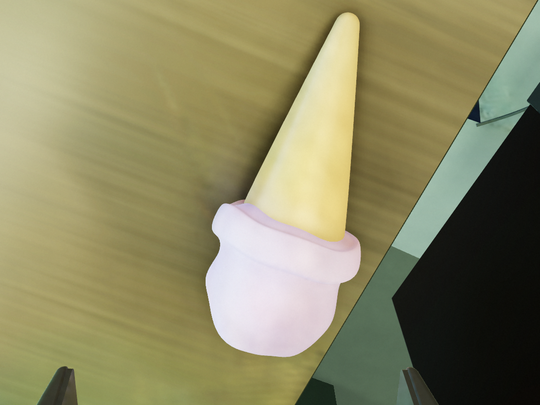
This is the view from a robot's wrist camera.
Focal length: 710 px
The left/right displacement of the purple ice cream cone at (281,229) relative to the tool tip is 1cm to the right.
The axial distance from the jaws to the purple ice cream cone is 4cm.
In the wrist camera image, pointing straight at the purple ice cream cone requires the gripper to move up.
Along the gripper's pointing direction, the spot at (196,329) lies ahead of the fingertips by 8cm.
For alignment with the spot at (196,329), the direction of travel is left.
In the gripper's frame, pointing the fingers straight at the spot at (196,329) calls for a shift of 1cm to the left and 4cm down.
